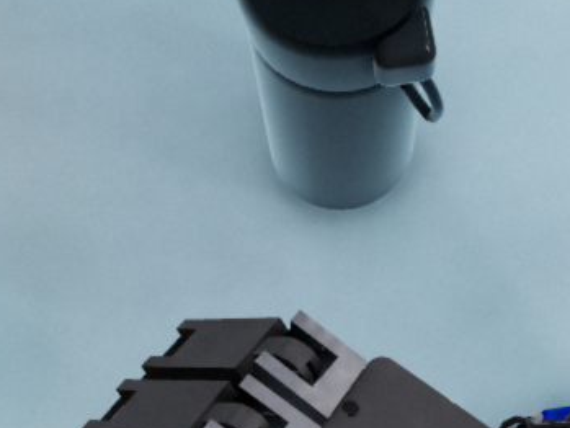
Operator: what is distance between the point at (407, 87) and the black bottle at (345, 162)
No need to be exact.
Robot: 0.07 m.
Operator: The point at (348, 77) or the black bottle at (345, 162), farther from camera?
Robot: The black bottle at (345, 162).
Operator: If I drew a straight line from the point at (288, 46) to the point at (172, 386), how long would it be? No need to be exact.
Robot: 0.13 m.
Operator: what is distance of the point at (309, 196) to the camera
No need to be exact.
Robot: 0.69 m.
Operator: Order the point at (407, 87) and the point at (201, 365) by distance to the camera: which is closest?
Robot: The point at (201, 365).
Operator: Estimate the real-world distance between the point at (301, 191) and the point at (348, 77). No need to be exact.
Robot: 0.15 m.
